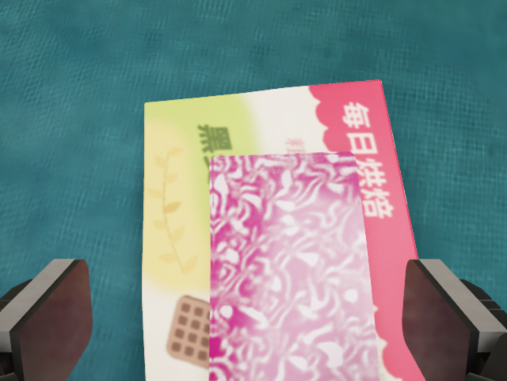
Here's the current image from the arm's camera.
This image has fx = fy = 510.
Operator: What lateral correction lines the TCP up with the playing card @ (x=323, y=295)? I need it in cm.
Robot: right 3 cm
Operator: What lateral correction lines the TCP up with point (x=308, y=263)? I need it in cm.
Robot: right 2 cm
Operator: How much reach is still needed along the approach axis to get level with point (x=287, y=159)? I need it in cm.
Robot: approximately 8 cm
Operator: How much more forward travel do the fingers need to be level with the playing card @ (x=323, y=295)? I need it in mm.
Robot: approximately 46 mm
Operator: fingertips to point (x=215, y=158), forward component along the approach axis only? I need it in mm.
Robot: approximately 77 mm
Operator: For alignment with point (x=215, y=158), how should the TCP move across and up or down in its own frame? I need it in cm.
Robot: left 1 cm, then up 2 cm
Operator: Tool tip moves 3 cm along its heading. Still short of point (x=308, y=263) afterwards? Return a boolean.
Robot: true
